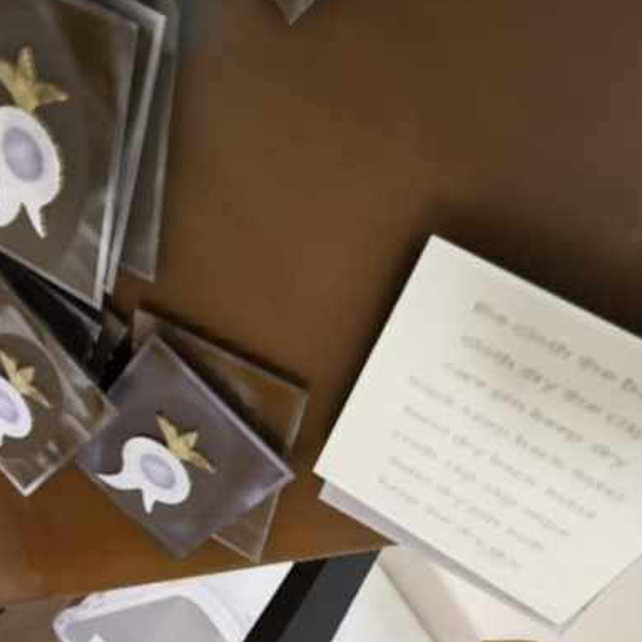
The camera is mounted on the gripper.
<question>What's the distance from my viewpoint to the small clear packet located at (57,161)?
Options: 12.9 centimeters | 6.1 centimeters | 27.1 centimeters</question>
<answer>12.9 centimeters</answer>
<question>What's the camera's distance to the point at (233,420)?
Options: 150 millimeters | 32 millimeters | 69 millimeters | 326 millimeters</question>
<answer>150 millimeters</answer>
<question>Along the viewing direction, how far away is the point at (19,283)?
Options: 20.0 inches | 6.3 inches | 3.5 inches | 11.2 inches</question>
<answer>6.3 inches</answer>
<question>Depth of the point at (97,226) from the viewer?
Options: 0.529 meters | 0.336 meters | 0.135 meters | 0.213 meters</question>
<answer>0.135 meters</answer>
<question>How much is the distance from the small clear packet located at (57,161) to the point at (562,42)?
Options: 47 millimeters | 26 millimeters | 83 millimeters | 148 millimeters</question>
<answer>83 millimeters</answer>
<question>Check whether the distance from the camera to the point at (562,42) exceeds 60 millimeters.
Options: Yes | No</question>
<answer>Yes</answer>
